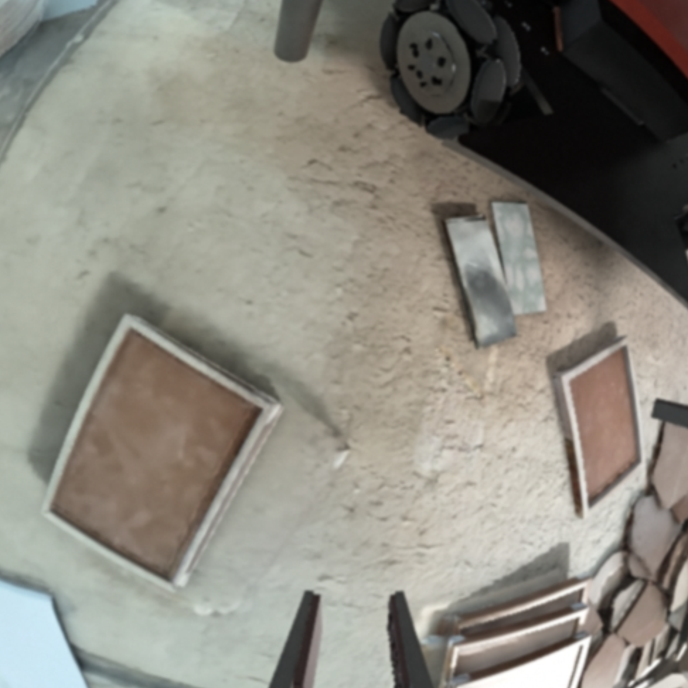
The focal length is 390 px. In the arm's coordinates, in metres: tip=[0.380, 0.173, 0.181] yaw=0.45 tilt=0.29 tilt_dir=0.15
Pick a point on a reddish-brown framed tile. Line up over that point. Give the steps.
Reddish-brown framed tile: at (592, 448)
Going straight down, the gripper lands at: (297, 477)
Error right in the image ≈ 0.333 m
Error up in the image ≈ -0.010 m, ignoring height (the point only appears above the landing spot because of the viewpoint)
Image right, in the arm's axes = (cos(yaw), sin(yaw)) = (cos(0.45), sin(0.45)) = (0.900, 0.435)
Image up, in the arm's axes = (-sin(yaw), cos(yaw)) = (-0.435, 0.900)
Move = error right × image right + error up × image up = 0.333 × (0.900, 0.435) + (-0.010) × (-0.435, 0.900) = (0.304, 0.136) m
New position = tip + move = (0.380, 0.173) + (0.304, 0.136) = (0.684, 0.309) m
Distance to move = √(0.304² + 0.136²) = 0.333 m
Lined up to begin with (within 0.02 m)? 0.333 ≥ 0.02, so no
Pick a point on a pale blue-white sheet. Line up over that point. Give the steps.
Pale blue-white sheet: at (21, 619)
Going straight down, the gripper lands at: (297, 477)
Error right in the image ≈ -0.304 m
Error up in the image ≈ -0.169 m
Image right, in the arm's axes = (cos(yaw), sin(yaw)) = (cos(0.45), sin(0.45)) = (0.900, 0.435)
Image up, in the arm's axes = (-sin(yaw), cos(yaw)) = (-0.435, 0.900)
Move = error right × image right + error up × image up = -0.304 × (0.900, 0.435) + (-0.169) × (-0.435, 0.900) = (-0.200, -0.284) m
New position = tip + move = (0.380, 0.173) + (-0.200, -0.284) = (0.180, -0.111) m
Distance to move = √((-0.200)² + (-0.284)²) = 0.347 m
Lined up to begin with (within 0.02 m)? 0.347 ≥ 0.02, so no
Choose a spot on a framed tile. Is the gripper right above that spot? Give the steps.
Framed tile: at (115, 473)
Going straight down, the gripper lands at: (297, 477)
Error right in the image ≈ -0.146 m
Error up in the image ≈ 0.011 m
Image right, in the arm's axes = (cos(yaw), sin(yaw)) = (cos(0.45), sin(0.45)) = (0.900, 0.435)
Image up, in the arm's axes = (-sin(yaw), cos(yaw)) = (-0.435, 0.900)
Move = error right × image right + error up × image up = -0.146 × (0.900, 0.435) + 0.011 × (-0.435, 0.900) = (-0.136, -0.054) m
New position = tip + move = (0.380, 0.173) + (-0.136, -0.054) = (0.244, 0.119) m
Distance to move = √((-0.136)² + (-0.054)²) = 0.146 m
Lined up (within 0.02 m)? 0.146 ≥ 0.02, so no
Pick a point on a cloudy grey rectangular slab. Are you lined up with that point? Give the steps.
Cloudy grey rectangular slab: at (473, 276)
Going straight down, the gripper lands at: (297, 477)
Error right in the image ≈ 0.157 m
Error up in the image ≈ 0.172 m
Image right, in the arm's axes = (cos(yaw), sin(yaw)) = (cos(0.45), sin(0.45)) = (0.900, 0.435)
Image up, in the arm's axes = (-sin(yaw), cos(yaw)) = (-0.435, 0.900)
Move = error right × image right + error up × image up = 0.157 × (0.900, 0.435) + 0.172 × (-0.435, 0.900) = (0.066, 0.223) m
New position = tip + move = (0.380, 0.173) + (0.066, 0.223) = (0.446, 0.396) m
Distance to move = √(0.066² + 0.223²) = 0.233 m
Lined up (within 0.02 m)? 0.233 ≥ 0.02, so no
